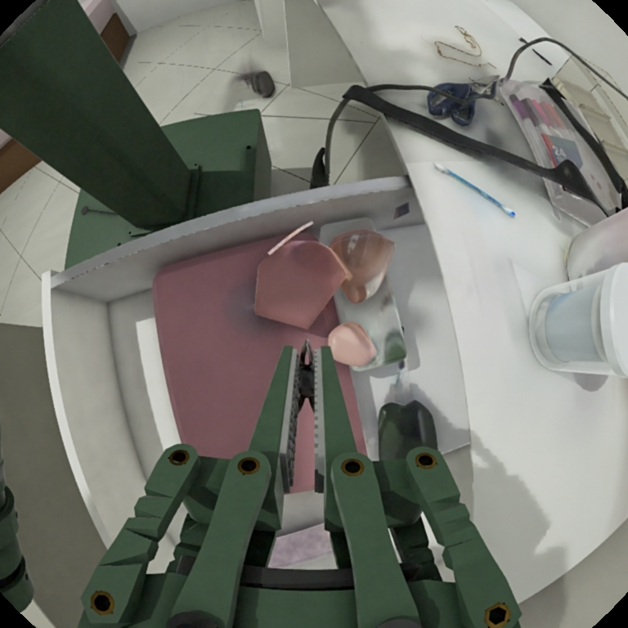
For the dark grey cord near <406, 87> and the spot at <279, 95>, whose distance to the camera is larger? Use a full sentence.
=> From the camera's viewpoint, the farther of the dark grey cord near <406, 87> and the spot at <279, 95> is the spot at <279, 95>.
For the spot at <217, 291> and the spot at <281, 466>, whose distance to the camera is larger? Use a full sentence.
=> From the camera's viewpoint, the farther of the spot at <217, 291> and the spot at <281, 466> is the spot at <217, 291>.
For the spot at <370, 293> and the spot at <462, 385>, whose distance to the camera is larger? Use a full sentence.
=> From the camera's viewpoint, the farther of the spot at <370, 293> and the spot at <462, 385> is the spot at <462, 385>.
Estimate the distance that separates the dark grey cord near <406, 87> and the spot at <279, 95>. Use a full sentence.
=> Measured point to point, the dark grey cord near <406, 87> and the spot at <279, 95> are 1147 mm apart.
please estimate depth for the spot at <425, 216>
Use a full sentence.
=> From the lens, the spot at <425, 216> is about 194 mm away.
